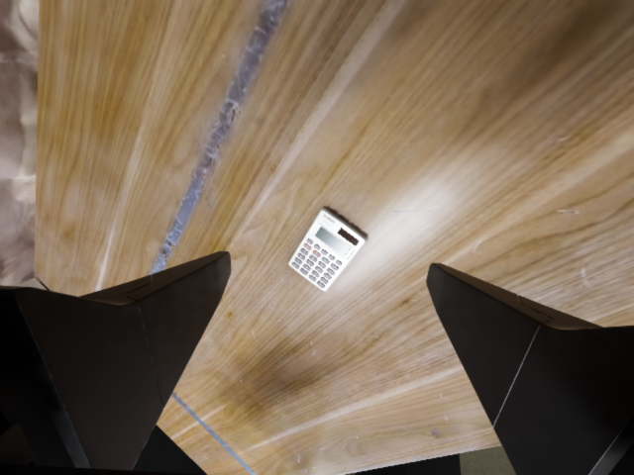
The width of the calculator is 5.7cm.
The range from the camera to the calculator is 28.6cm.
